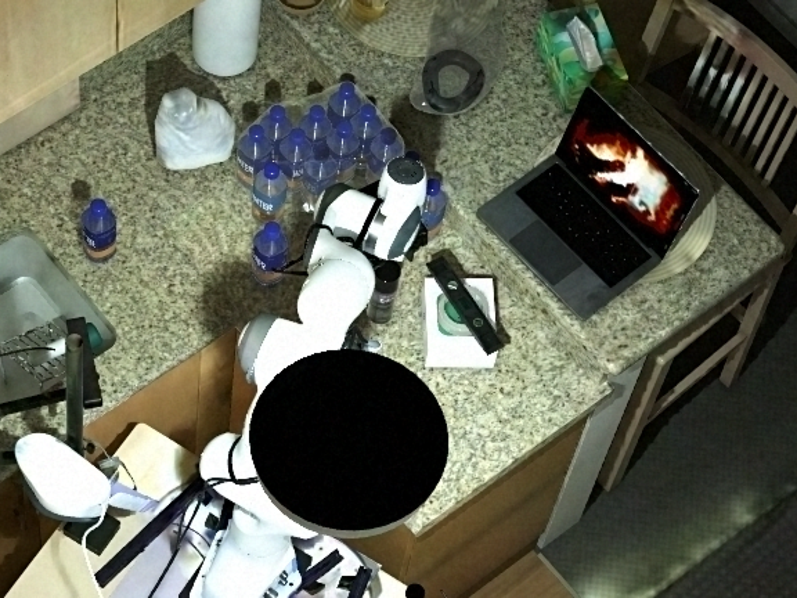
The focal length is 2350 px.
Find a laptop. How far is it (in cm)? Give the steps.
Location: (605, 183)
Edges: (530, 271), (652, 145)
Size in pixels = √((652 − 530)² + (271 − 145)²) = 175 px
Actual size ≈ 33.9 cm
Depth = focal length × actual size / size in pixels = 2350 × 33.9 / 175 = 455.2 cm
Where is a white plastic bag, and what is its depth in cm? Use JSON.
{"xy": [186, 115], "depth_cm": 457.0}
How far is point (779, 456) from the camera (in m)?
5.520
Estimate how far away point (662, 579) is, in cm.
534.5
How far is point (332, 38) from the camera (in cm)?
480.9
